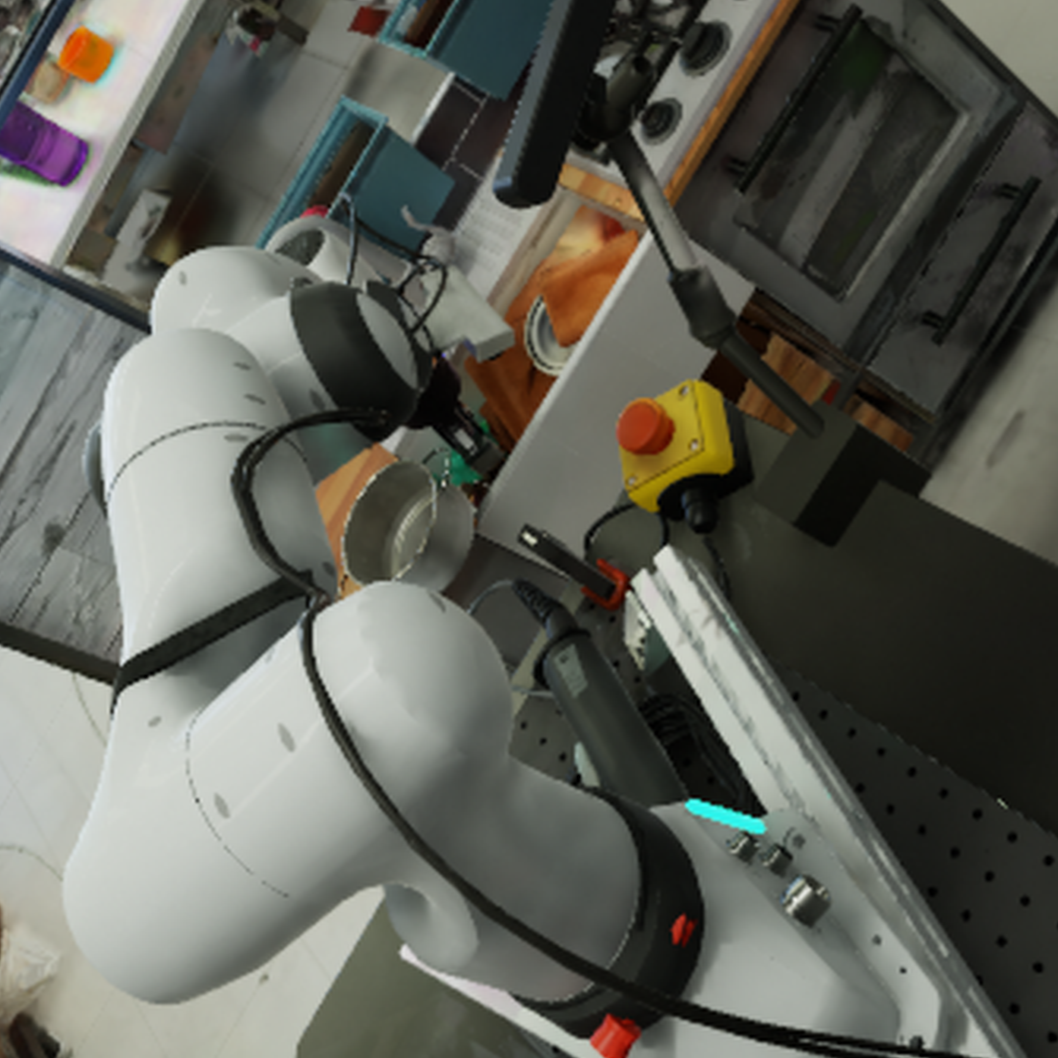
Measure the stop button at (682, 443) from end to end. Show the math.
Actual span ≈ 10.6 cm
Opposite edges: (671, 388), (700, 533)
Span in pixels = √((700 − 671)² + (533 − 388)²) = 148 px
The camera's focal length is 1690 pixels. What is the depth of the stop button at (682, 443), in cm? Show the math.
Distance = focal length × actual span ÷ span in pixels = 1690 × 10.6 ÷ 148 = 121.0 cm
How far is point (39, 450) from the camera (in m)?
1.640
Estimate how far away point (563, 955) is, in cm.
69.2
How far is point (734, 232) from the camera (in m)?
1.669
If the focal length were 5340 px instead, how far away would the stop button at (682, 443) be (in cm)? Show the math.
Distance = focal length × actual span ÷ span in pixels = 5340 × 10.6 ÷ 148 = 382.5 cm
